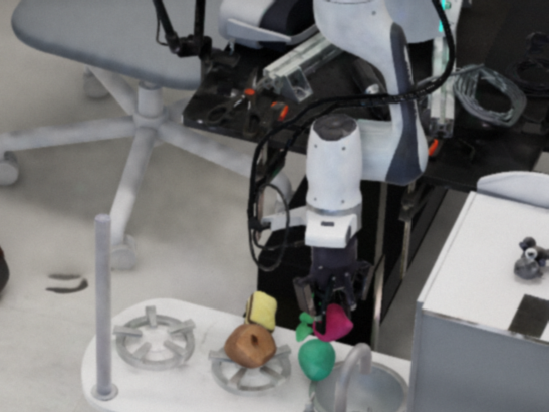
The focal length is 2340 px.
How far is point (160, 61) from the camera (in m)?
4.57
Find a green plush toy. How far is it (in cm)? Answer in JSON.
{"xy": [319, 365], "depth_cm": 381.9}
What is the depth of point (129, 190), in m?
4.78
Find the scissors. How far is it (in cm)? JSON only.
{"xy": [252, 87], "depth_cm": 404.9}
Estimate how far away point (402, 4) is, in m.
4.04
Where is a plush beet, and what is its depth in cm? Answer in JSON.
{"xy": [333, 323], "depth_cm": 373.4}
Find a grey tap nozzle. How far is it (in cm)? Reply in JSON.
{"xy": [365, 369], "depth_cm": 372.2}
